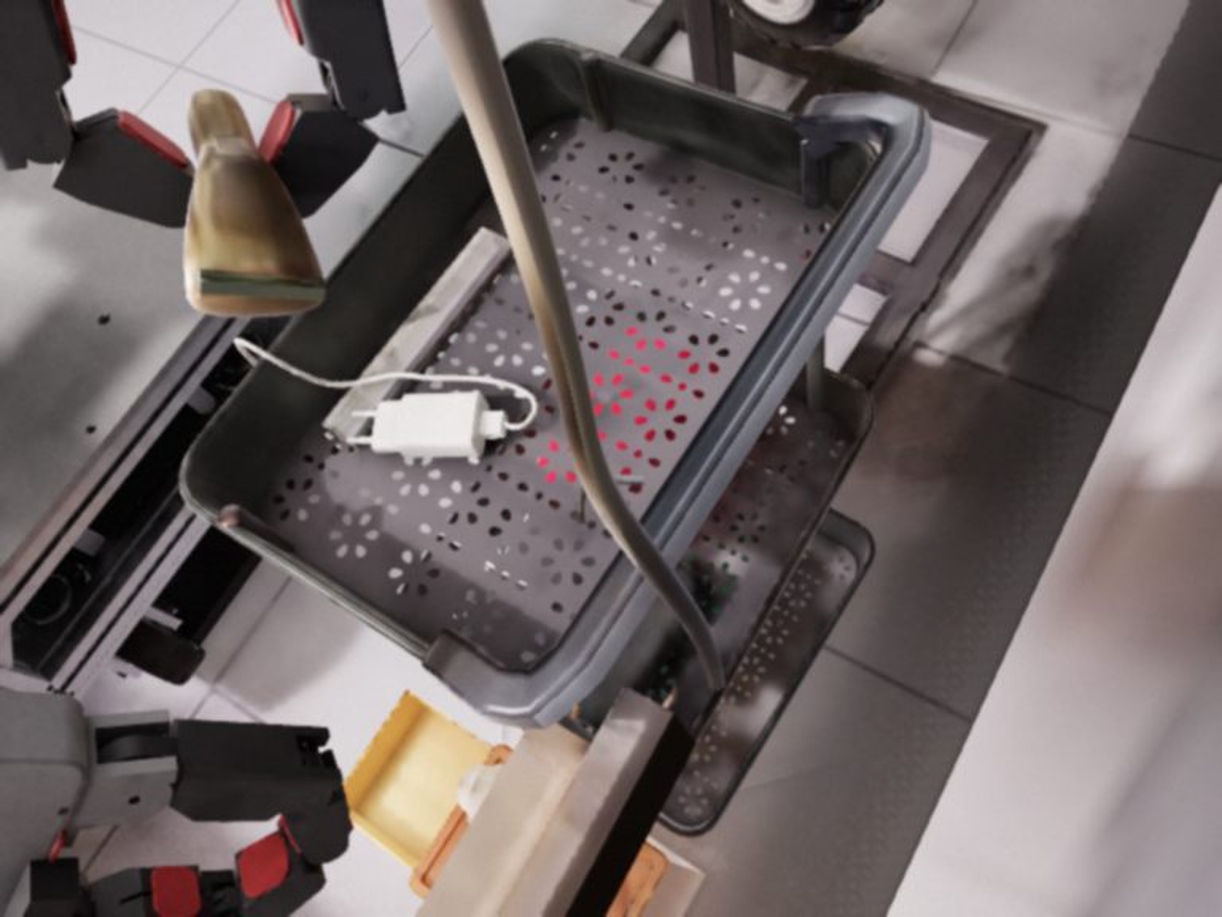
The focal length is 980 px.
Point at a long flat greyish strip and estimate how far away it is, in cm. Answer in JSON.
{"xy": [427, 333], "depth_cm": 62.0}
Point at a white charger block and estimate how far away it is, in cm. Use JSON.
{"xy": [404, 417], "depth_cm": 58.0}
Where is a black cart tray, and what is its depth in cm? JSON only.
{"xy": [809, 190], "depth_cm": 59.7}
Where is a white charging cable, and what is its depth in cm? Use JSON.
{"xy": [497, 425], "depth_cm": 57.2}
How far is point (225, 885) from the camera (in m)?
0.609
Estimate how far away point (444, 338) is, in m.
0.620
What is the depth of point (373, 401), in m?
0.606
